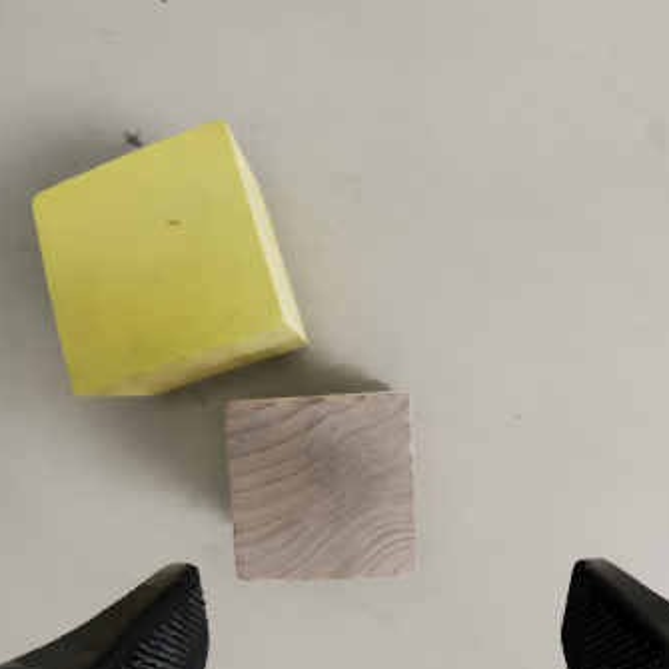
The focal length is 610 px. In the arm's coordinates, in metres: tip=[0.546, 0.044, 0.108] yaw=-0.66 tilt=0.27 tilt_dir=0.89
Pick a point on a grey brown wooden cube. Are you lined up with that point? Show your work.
Grey brown wooden cube: at (310, 458)
Going straight down, the gripper lands at: (380, 553)
Error right in the picture: about -0.018 m
Error up in the picture: about 0.025 m
Picture right, in the arm's axes = (cos(yaw), sin(yaw)) = (cos(-0.66), sin(-0.66)) = (0.790, -0.613)
Picture up, in the arm's axes = (-sin(yaw), cos(yaw)) = (0.613, 0.790)
Move = error right * picture right + error up * picture up = -0.018 * (0.790, -0.613) + 0.025 * (0.613, 0.790) = (0.001, 0.031) m
New position = tip + move = (0.546, 0.044) + (0.001, 0.031) = (0.547, 0.075) m
Distance to move = sqrt(0.001^2 + 0.031^2) = 0.031 m
Lined up (within 0.02 m)? 0.031 >= 0.02, so no
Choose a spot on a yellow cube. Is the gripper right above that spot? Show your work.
Yellow cube: at (194, 244)
Going straight down, the gripper lands at: (380, 553)
Error right in the picture: about -0.046 m
Error up in the picture: about 0.081 m
Picture right, in the arm's axes = (cos(yaw), sin(yaw)) = (cos(-0.66), sin(-0.66)) = (0.790, -0.613)
Picture up, in the arm's axes = (-sin(yaw), cos(yaw)) = (0.613, 0.790)
Move = error right * picture right + error up * picture up = -0.046 * (0.790, -0.613) + 0.081 * (0.613, 0.790) = (0.013, 0.092) m
New position = tip + move = (0.546, 0.044) + (0.013, 0.092) = (0.559, 0.136) m
Distance to move = sqrt(0.013^2 + 0.092^2) = 0.093 m
Lined up (within 0.02 m)? 0.093 >= 0.02, so no
